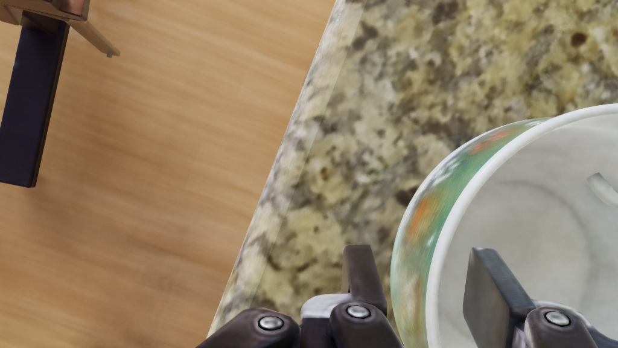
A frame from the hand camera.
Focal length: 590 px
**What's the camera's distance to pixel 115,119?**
1.097 m.

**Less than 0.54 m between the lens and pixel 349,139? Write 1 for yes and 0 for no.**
1

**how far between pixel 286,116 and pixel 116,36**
0.345 m.

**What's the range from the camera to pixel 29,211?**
1.086 m.

